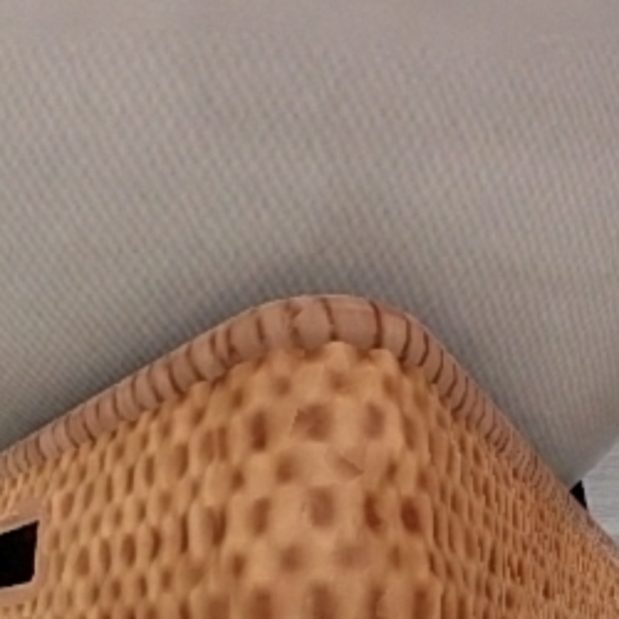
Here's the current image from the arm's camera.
[request] Pixel [172, 446] and pixel [600, 486]: which one is nearer to the camera?
[1] pixel [600, 486] [2] pixel [172, 446]
[reply] 2
[request] Find the distance between pixel [367, 437] and pixel [600, 486].
[1] 959 millimetres [2] 2852 millimetres [3] 4917 millimetres [4] 1654 millimetres
[reply] 4
[request] i need the depth for pixel [612, 474]
[1] 851 millimetres [2] 1389 millimetres
[reply] 2
[request] Distance from camera to pixel [427, 474]: does it exceed 50 millimetres?
[1] Yes [2] No
[reply] 1
[request] Depth reading at pixel [367, 437]?
[1] 205 millimetres [2] 882 millimetres [3] 99 millimetres [4] 425 millimetres
[reply] 3
[request] distance from pixel [172, 446] to pixel [427, 474]?
[1] 26 millimetres [2] 50 millimetres [3] 99 millimetres
[reply] 2
